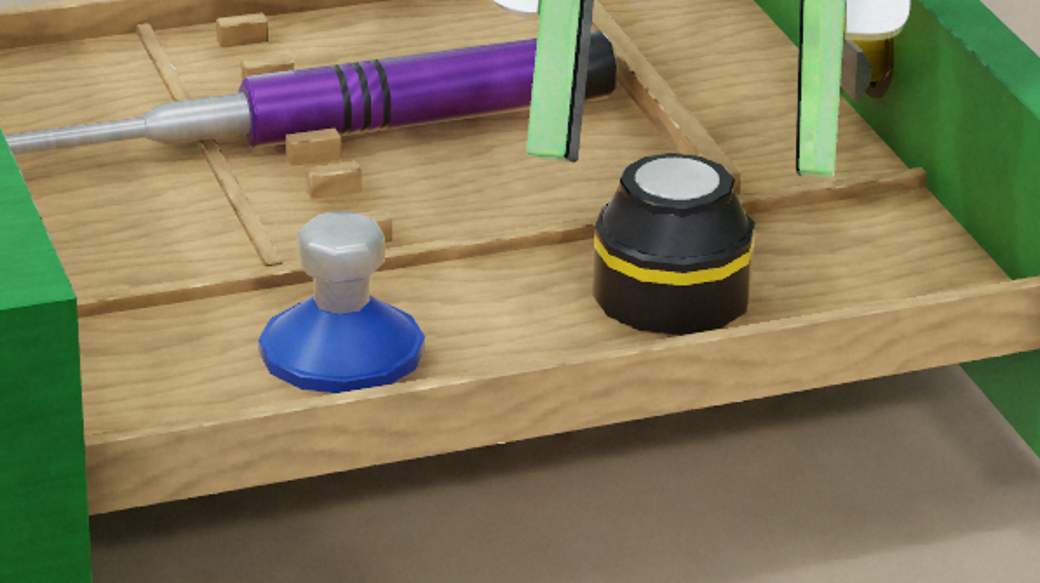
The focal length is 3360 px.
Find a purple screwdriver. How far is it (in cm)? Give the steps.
Pixel: (349, 91)
Endpoints: (269, 73), (279, 144)
Size in pixels = sqrt((279 - 269)^2 + (144 - 73)^2) = 72 px
Physical size: about 1.4 cm
Distance from the camera = focal length * physical size / size in pixels = 3360 * 1.4 / 72 = 65.3 cm
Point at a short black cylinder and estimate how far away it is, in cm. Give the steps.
Pixel: (690, 244)
Endpoints: (669, 335), (679, 153)
Size in pixels = sqrt((679 - 669)^2 + (335 - 153)^2) = 182 px
Physical size: about 3.3 cm
Distance from the camera = focal length * physical size / size in pixels = 3360 * 3.3 / 182 = 60.9 cm
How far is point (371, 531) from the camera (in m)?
0.619
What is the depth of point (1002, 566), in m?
0.618
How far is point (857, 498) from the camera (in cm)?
63.6
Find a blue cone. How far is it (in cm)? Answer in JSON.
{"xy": [342, 336], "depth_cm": 57.9}
